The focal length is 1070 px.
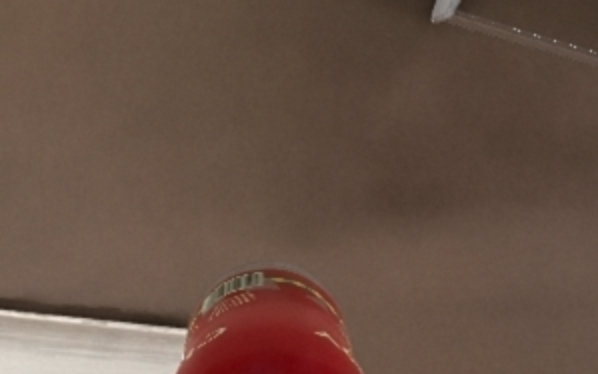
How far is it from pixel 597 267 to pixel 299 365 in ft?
0.973

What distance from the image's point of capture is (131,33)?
1.510 ft

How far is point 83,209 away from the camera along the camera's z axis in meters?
0.466

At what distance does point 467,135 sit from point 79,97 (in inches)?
6.73

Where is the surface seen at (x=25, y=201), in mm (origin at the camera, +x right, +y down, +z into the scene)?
(-120, 6, 464)

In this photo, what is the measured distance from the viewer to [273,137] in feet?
1.537

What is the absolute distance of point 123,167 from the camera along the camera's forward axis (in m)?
0.465

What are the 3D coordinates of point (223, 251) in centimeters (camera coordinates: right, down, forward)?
(-3.4, 2.8, 47.1)

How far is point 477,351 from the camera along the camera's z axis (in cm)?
48.3

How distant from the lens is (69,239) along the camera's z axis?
46.6 centimetres

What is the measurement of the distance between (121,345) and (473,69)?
7.76 inches

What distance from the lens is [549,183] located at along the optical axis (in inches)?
18.85

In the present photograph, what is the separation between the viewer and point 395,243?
0.476 meters

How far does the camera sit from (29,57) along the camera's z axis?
0.458m

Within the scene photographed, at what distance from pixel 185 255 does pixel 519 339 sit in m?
0.155

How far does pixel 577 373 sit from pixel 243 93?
0.197 metres

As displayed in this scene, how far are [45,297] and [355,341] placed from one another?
0.140 metres

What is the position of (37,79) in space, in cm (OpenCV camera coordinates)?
(-11.4, -4.7, 45.9)
